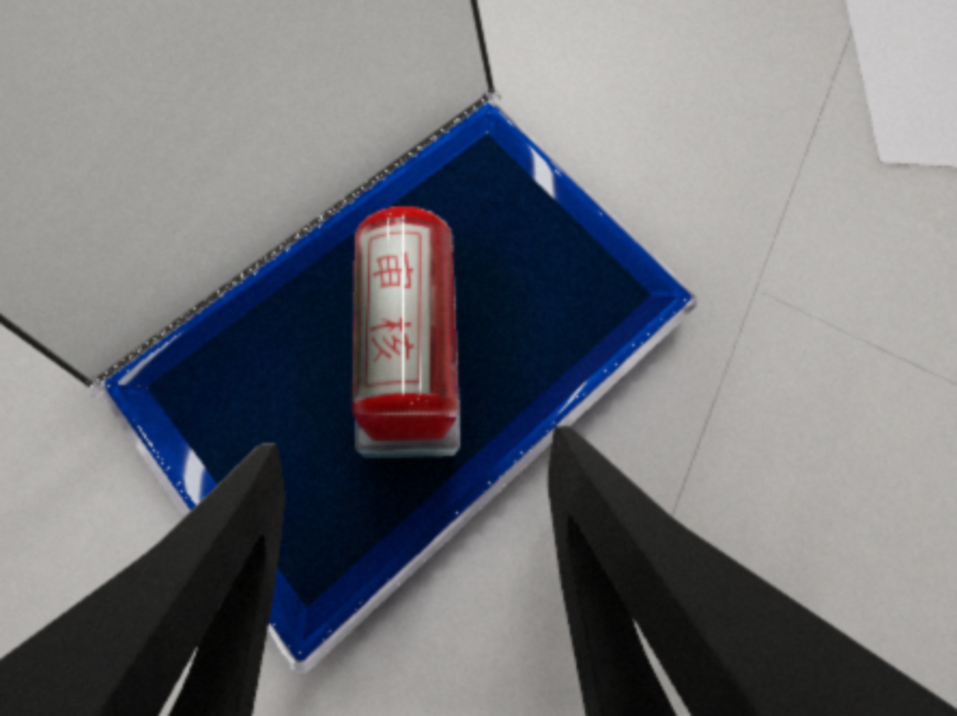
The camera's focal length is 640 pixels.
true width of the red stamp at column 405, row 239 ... 1.9 centimeters
